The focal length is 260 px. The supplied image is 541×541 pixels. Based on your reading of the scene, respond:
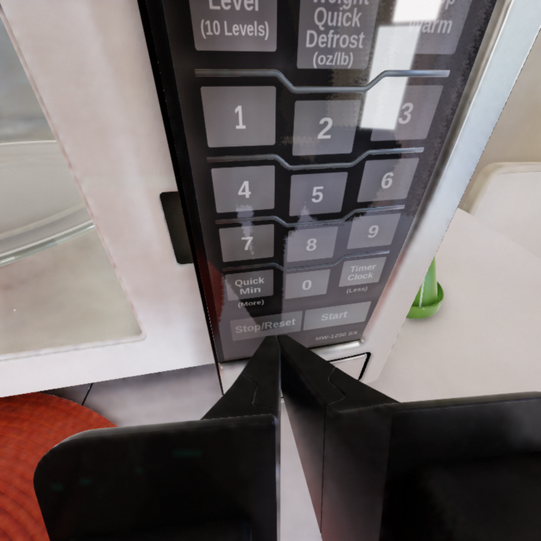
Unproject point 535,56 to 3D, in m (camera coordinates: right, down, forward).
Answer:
(0.477, -0.386, 0.477)

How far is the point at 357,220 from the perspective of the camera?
84mm

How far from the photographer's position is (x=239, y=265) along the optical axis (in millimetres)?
86

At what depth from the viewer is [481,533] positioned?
0.028 meters

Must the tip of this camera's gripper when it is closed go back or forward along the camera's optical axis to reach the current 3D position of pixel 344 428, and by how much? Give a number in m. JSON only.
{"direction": "back", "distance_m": 0.060}

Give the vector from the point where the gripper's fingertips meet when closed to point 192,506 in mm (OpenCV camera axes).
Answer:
(-12, -1, -73)

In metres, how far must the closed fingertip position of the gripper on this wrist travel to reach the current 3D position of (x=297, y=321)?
0.014

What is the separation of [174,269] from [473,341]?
23.4cm

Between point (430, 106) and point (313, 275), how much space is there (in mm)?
57

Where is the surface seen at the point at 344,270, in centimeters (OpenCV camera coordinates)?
(2.7, 0.0, 9.6)

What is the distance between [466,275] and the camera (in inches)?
11.11

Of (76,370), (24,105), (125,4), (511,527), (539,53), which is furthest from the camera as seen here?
(539,53)

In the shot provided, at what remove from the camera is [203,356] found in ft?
0.515

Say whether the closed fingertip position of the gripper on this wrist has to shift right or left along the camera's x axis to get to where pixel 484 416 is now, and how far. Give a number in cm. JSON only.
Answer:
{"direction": "right", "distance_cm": 2.6}

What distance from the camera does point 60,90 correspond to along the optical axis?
0.074m

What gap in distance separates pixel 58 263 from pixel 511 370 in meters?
0.340

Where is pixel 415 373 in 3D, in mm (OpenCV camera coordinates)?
(104, 74, 190)

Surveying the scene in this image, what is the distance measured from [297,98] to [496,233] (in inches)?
16.52

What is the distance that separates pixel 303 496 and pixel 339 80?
0.174 metres

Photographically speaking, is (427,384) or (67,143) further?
(427,384)

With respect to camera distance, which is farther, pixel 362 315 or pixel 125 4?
pixel 362 315

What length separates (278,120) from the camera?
0.063 meters

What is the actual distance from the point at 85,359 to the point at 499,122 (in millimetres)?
777

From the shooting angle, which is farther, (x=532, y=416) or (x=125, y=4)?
(x=125, y=4)

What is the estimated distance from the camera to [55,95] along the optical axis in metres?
0.074

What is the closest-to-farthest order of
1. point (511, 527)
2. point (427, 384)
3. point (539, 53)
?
point (511, 527) → point (427, 384) → point (539, 53)

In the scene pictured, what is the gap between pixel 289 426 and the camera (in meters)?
0.161
